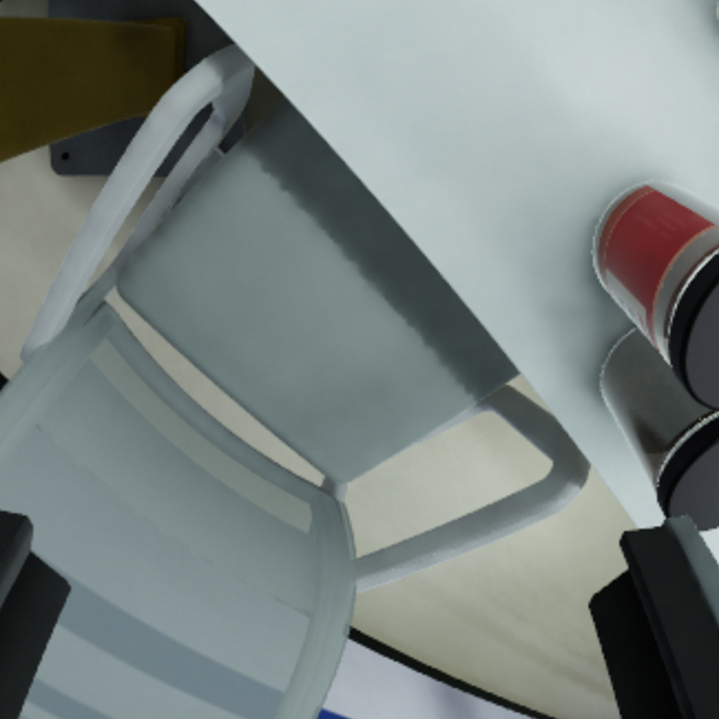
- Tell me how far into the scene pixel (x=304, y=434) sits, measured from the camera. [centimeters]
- 71.3 cm
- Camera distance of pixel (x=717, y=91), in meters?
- 0.237 m
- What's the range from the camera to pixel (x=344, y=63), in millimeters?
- 246 mm
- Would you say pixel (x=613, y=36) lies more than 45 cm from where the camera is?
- no
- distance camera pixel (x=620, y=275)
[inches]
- 10.0 in
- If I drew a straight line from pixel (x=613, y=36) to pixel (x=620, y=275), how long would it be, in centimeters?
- 13.5 cm
